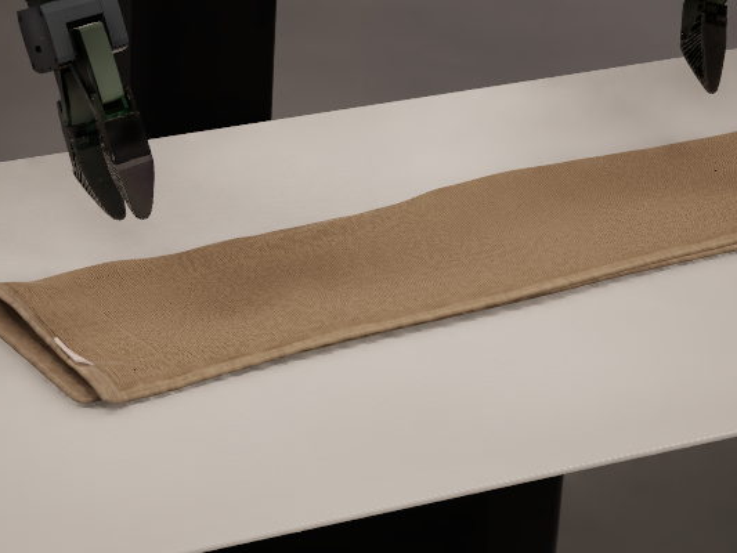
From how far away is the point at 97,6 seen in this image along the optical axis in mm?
2292

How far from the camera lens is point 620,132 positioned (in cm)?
266.6

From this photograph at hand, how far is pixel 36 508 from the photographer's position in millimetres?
2070

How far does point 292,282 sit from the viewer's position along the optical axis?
7.730 ft

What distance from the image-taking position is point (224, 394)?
222.0 centimetres

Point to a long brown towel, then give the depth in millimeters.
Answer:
(101,344), 2251 millimeters

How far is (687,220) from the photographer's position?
98.19 inches

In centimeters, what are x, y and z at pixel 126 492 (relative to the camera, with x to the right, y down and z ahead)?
(-15.6, 13.9, 209.3)

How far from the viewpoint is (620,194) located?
2.530m

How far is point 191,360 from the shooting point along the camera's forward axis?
2.242 metres

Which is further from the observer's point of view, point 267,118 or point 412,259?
point 267,118

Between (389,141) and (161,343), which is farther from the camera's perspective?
(389,141)

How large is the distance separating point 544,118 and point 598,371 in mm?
449

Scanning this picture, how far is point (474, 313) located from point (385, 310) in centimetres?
7.0

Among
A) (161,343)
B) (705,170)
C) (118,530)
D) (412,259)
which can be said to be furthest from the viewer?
(705,170)

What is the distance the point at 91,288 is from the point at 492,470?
0.355 m

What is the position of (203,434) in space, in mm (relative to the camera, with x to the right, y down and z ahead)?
(-110, 106, 2168)

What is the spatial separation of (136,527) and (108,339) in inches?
9.31
